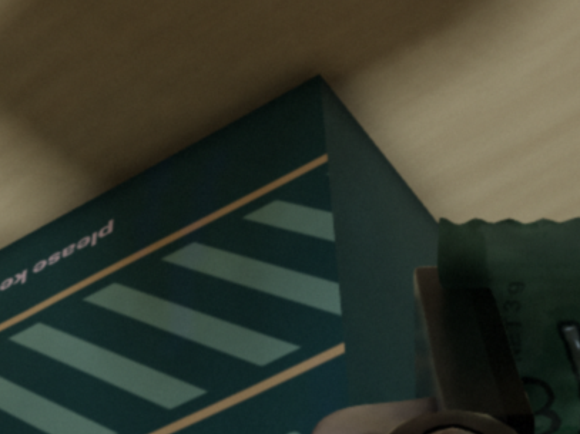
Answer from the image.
How far from the camera would you say point x=183, y=50 is in millimetres? About 406 mm
I'm wondering how far point x=215, y=246 is from point x=124, y=137. I need it in millimetres. About 53 mm
Is the camera closer to point x=70, y=246 than to point x=255, y=340? No
Quick one: depth of point x=354, y=43 in millimetres? About 406 mm
Please report the distance between the lens and point x=124, y=137. I need it in millimetres. About 423 mm
